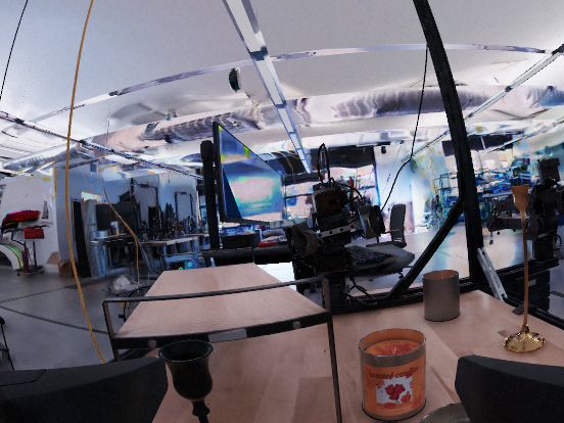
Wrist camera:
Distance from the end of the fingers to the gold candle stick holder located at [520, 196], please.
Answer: 40.9 cm
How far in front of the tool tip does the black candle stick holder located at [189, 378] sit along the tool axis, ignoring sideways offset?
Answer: 7.1 cm
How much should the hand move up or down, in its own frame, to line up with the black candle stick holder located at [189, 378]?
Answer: down 4.1 cm
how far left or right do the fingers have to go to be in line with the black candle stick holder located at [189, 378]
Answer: left 6.5 cm
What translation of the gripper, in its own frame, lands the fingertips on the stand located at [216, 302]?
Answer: left 10.8 cm, down 4.9 cm, forward 26.4 cm
